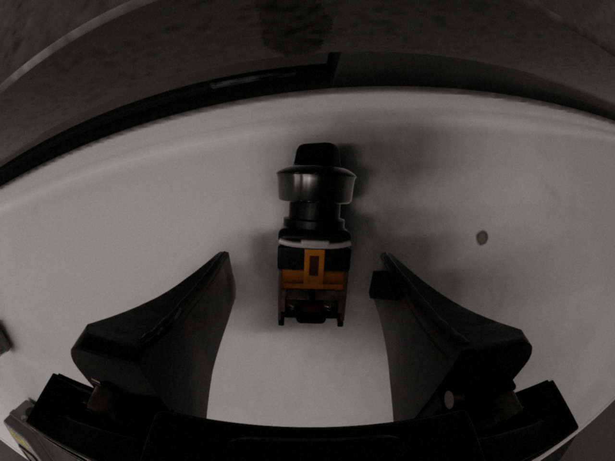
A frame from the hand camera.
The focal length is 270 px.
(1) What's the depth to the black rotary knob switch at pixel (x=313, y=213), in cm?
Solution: 10.4 cm
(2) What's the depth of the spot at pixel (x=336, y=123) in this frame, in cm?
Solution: 12.7 cm
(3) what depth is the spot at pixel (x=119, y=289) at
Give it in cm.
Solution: 13.5 cm
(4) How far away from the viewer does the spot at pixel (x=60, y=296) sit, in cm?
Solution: 13.5 cm
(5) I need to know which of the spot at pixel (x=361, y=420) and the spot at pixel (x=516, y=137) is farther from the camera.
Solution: the spot at pixel (x=361, y=420)
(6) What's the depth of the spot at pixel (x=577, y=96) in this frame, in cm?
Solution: 12.6 cm
